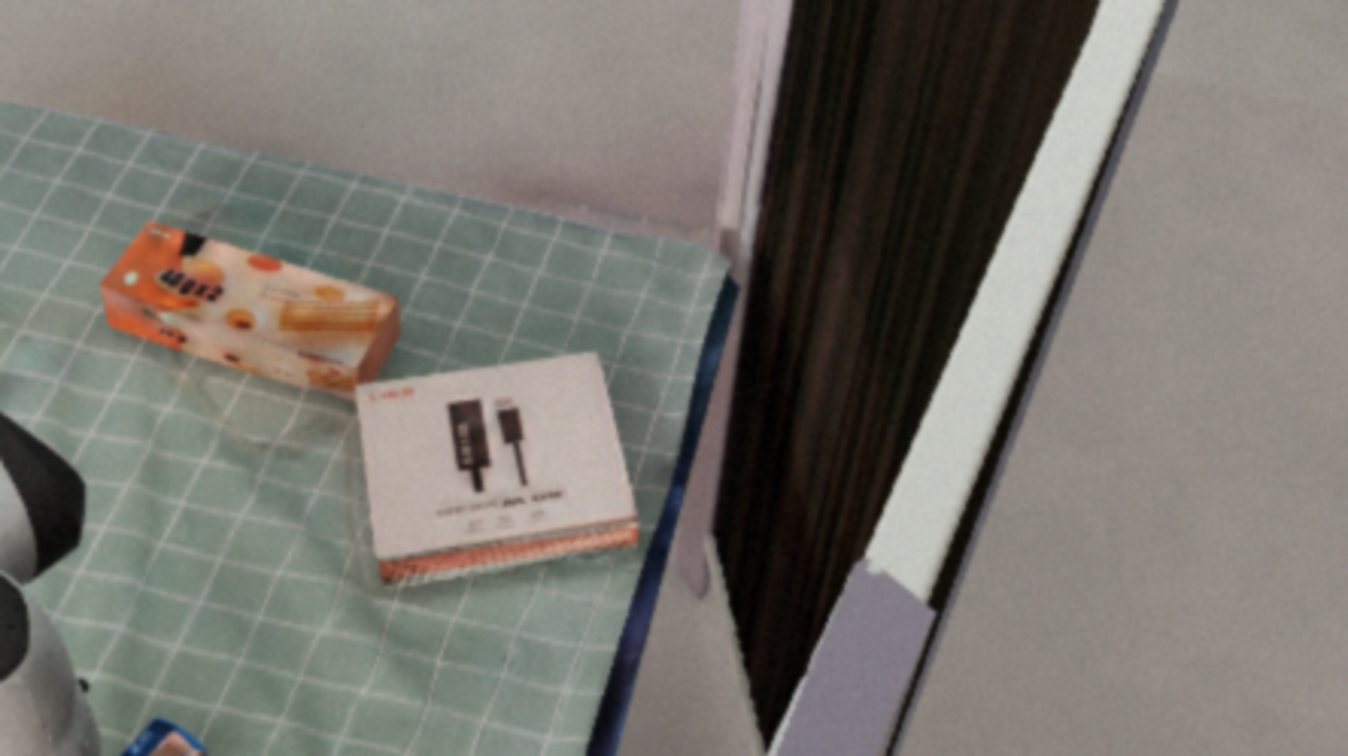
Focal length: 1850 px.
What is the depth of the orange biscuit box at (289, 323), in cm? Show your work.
Real size ≈ 22.9 cm
Opposite edges: (112, 269), (388, 354)
Size in pixels = sqrt((388 - 112)^2 + (354 - 269)^2) = 289 px
Depth = focal length * real size / size in pixels = 1850 * 22.9 / 289 = 146.6 cm
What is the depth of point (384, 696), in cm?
137.7
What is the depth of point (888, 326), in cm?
133.8
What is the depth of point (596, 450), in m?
1.490
